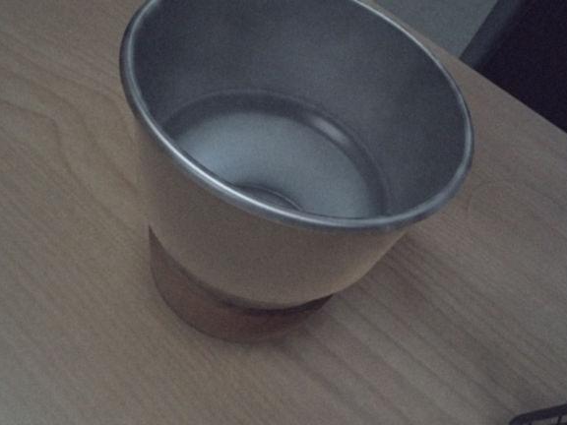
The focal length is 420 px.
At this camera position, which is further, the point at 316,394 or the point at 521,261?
the point at 521,261

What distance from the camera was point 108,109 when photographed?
0.18 m

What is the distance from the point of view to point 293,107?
14.2cm

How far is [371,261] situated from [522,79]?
39.3 centimetres

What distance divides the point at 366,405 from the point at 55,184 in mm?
133

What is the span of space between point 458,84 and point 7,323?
25.8 cm

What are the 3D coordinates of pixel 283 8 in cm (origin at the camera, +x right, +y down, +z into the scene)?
(0.0, -5.6, 11.4)

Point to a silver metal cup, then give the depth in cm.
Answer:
(278, 164), 16.1 cm

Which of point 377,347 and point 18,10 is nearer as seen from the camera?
point 377,347

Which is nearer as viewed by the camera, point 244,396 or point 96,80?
point 244,396

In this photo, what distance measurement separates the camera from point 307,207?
16.8cm

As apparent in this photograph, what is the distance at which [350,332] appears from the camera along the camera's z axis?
0.491 ft

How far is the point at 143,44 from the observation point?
89mm

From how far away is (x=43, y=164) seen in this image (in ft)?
0.51

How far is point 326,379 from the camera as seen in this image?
138 millimetres

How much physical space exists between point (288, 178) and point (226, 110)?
1.56 inches

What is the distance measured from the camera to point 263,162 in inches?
6.36

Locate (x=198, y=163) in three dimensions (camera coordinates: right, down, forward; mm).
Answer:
(-14, -8, 68)
